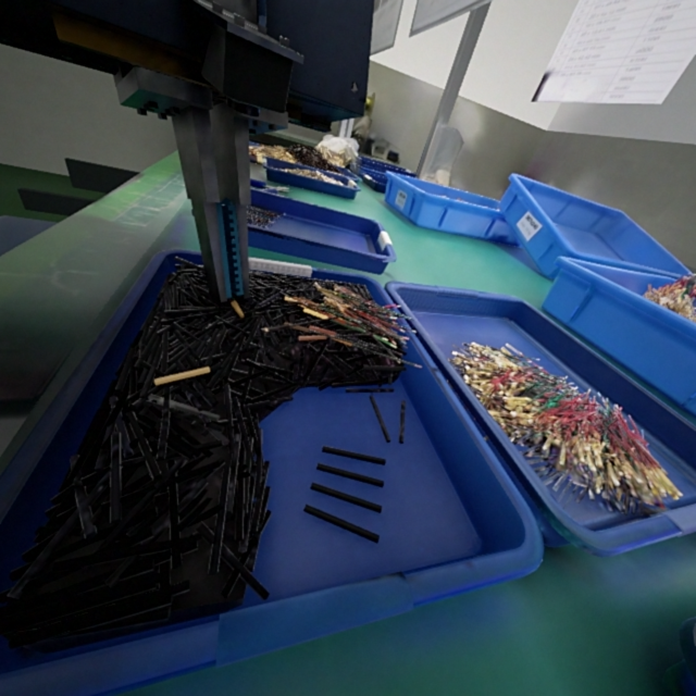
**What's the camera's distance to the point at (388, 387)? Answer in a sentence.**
Seen from the camera, the point at (388, 387) lies at a depth of 7.1in.

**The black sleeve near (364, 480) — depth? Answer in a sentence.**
From the lens, the black sleeve near (364, 480) is about 4.9in away.

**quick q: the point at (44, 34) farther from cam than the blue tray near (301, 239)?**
No

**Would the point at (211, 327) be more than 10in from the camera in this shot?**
No

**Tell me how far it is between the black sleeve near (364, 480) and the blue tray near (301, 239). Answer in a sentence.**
The direct distance between the black sleeve near (364, 480) and the blue tray near (301, 239) works out to 9.7in.

